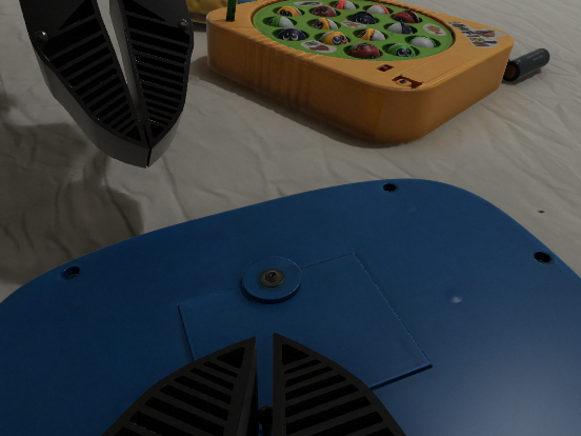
Can you tell how far the dark blue battery at (512,68) is from the camera (centimetres)? No need to be exact. Say it as you would aloud.

thirty-three centimetres

Estimate the sideways and vertical offset of the green fishing rod at (231,3) from the gripper's line of sight. Report lengths in centimetres. No need to be exact. Say it as you would aloud.

four centimetres left, then six centimetres up

How much left-right adjustment before the fingers are lined up with the dark blue battery at (512,68) (centimetres)? No need to be exact. Say it as you would aloud.

sixteen centimetres right

What is the projected distance from the fingertips to the green fishing rod at (231,3) along the approach direction (centimetres)? No need to be exact. Say it as you would aloud.

twenty-eight centimetres

